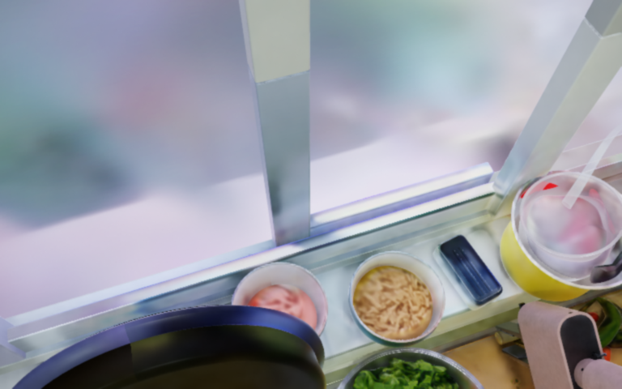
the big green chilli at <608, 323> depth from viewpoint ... 84.2 cm
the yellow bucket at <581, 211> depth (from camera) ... 70.6 cm
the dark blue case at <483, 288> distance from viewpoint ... 75.4 cm
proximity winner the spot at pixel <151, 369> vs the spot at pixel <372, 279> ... The spot at pixel <151, 369>
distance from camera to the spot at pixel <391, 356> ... 78.6 cm
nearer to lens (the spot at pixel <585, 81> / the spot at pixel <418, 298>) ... The spot at pixel <585, 81>
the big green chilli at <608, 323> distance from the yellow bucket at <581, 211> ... 25.4 cm
